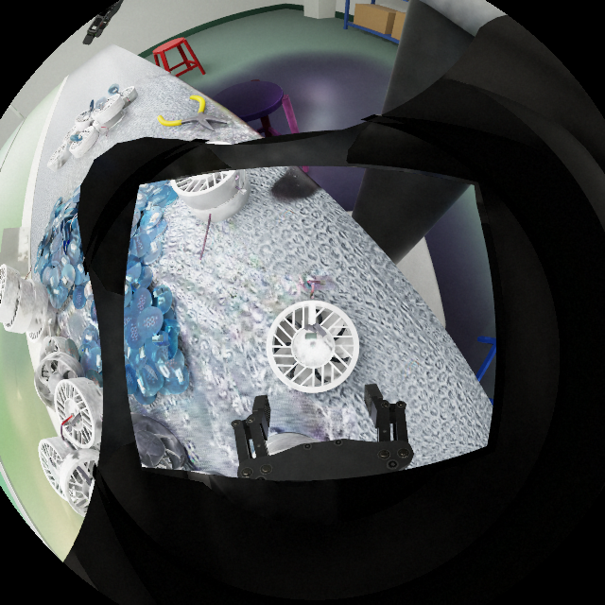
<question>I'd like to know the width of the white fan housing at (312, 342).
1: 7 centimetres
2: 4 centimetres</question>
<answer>1: 7 centimetres</answer>
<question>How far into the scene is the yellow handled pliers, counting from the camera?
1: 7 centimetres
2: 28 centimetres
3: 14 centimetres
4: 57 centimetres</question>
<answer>2: 28 centimetres</answer>
